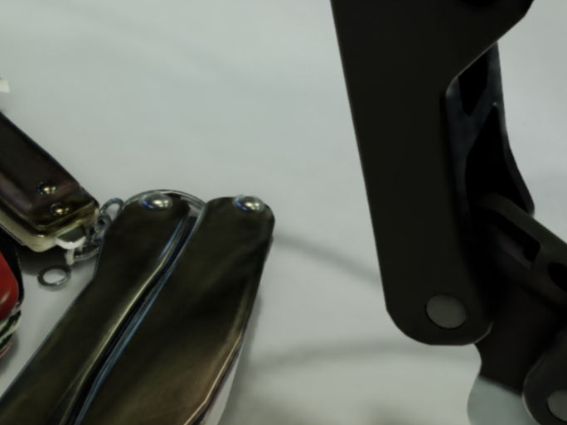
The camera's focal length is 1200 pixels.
Which lies at a shorter distance from the camera: pixel (x=230, y=46) or the multitool at (x=138, y=333)?
The multitool at (x=138, y=333).
Which lies at a shorter distance from the camera: pixel (x=157, y=137) or pixel (x=141, y=6)?
Pixel (x=157, y=137).
Which lies at a shorter distance from the camera: pixel (x=511, y=371) or pixel (x=147, y=185)?
Pixel (x=511, y=371).
From this vantage point, how far off is pixel (x=391, y=371)? Say it as you would aloud.
Twenty-five centimetres.
I need the actual distance from the multitool at (x=138, y=333) to pixel (x=511, y=371), not the on-screen one. Say it as you would aloud.
Eight centimetres.
How far back from the lens is pixel (x=249, y=218)? Say it as you would aloud.
Twenty-six centimetres.
